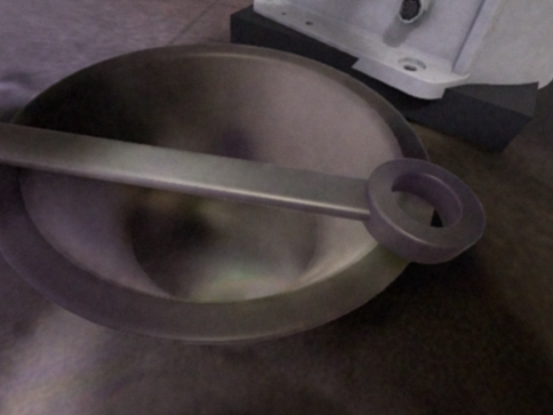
(1) Which is nearer to the camera, would you say: pixel (21, 344) or pixel (427, 15)?
Solution: pixel (21, 344)
(2) Compare the depth of pixel (458, 206) and pixel (32, 85). Which is farther?
Solution: pixel (32, 85)
(3) Pixel (207, 92) from pixel (63, 182), distance?
Solution: 77 millimeters
(4) depth check: pixel (448, 302) vs pixel (207, 92), which is farther
Solution: pixel (207, 92)
